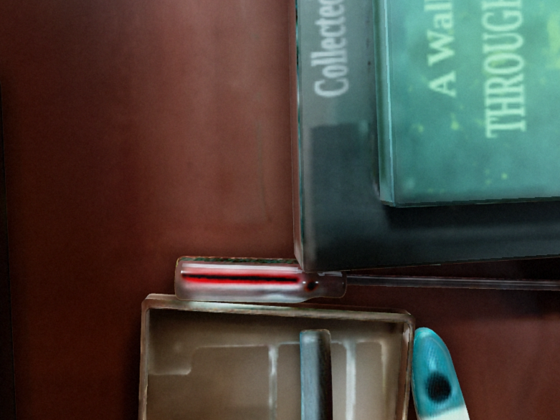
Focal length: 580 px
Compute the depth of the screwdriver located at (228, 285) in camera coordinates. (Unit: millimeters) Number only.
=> 186
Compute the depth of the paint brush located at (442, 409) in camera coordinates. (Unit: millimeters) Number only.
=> 200
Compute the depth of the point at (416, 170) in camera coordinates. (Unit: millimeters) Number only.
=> 153
